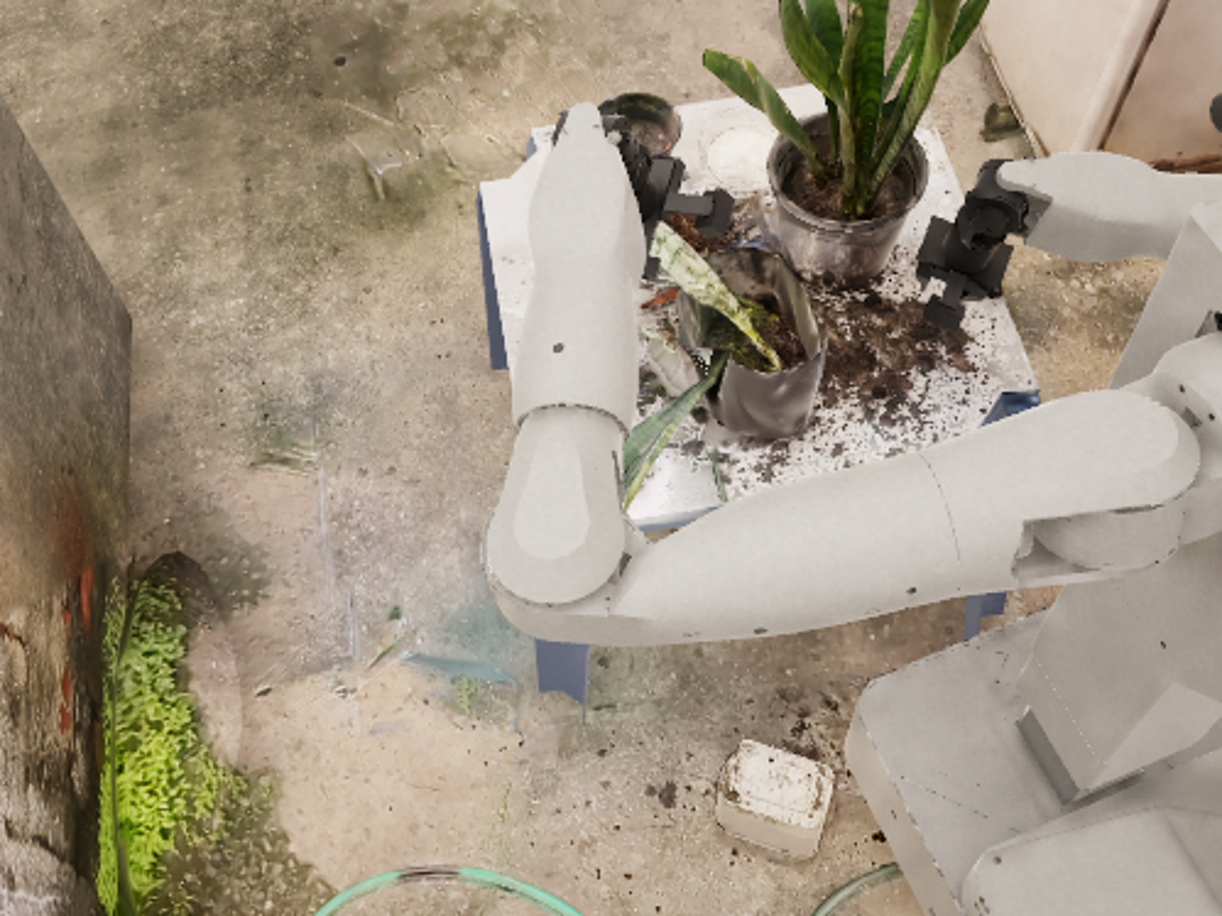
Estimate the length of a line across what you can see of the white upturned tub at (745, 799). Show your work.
Physical span ≈ 15.2 cm
Edges: (757, 844), (789, 749)
Apparent span = √((789 − 757)² + (844 − 749)²) = 100 px
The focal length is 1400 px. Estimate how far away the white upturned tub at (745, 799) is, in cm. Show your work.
Depth = focal length × physical span ÷ apparent span = 1400 × 15.2 ÷ 100 = 212.8 cm
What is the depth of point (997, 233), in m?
1.55
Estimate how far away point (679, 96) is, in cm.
285.5
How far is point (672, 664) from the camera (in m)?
2.21
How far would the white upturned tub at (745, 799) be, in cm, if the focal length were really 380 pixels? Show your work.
Depth = focal length × physical span ÷ apparent span = 380 × 15.2 ÷ 100 = 57.8 cm
